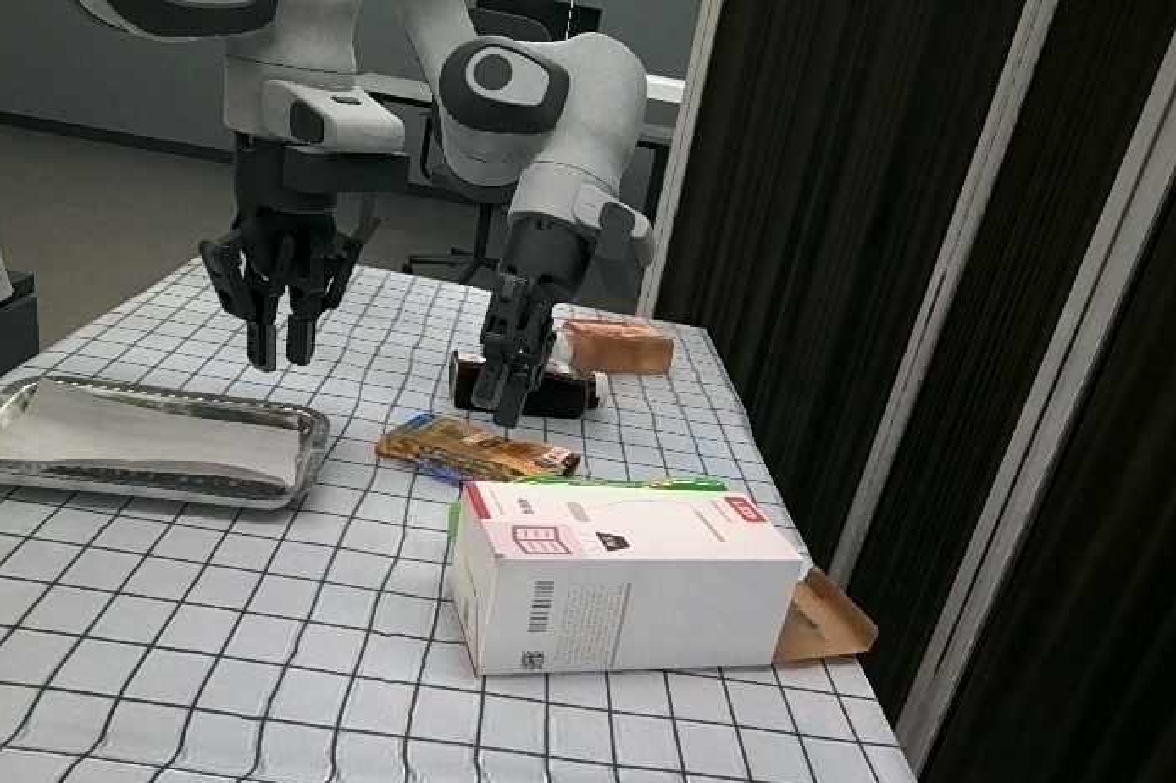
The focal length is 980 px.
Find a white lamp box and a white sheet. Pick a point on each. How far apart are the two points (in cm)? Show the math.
White lamp box: pixel (553, 592), depth ≈ 56.8 cm
White sheet: pixel (55, 421), depth ≈ 77.9 cm
Gap across the image ≈ 41.2 cm
Depth gap = 77.9 - 56.8 = 21.1 cm
Straight-line distance = sqrt(gap across the image^2 + depth gap^2) = sqrt(41.2^2 + 21.1^2) = 46.3 cm
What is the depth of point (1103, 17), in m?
1.037
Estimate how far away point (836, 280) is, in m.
1.491
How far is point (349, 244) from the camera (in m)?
0.767
